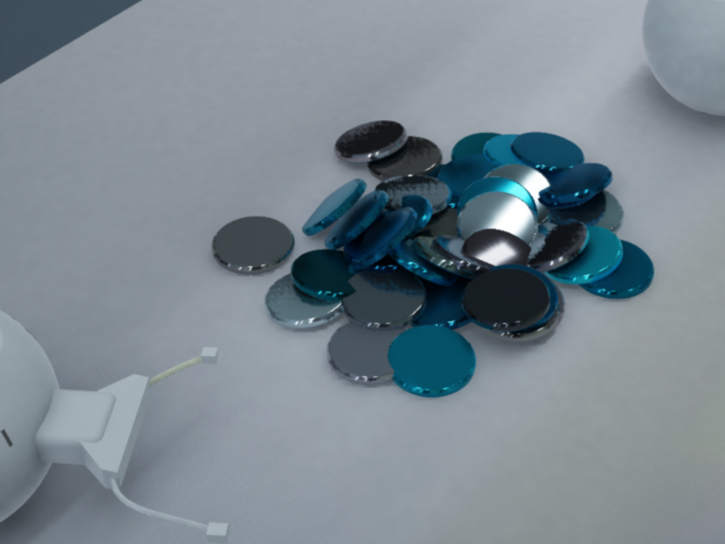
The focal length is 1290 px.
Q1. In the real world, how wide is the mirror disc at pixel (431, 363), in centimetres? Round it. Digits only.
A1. 3

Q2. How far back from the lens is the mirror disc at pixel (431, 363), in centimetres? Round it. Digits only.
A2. 39

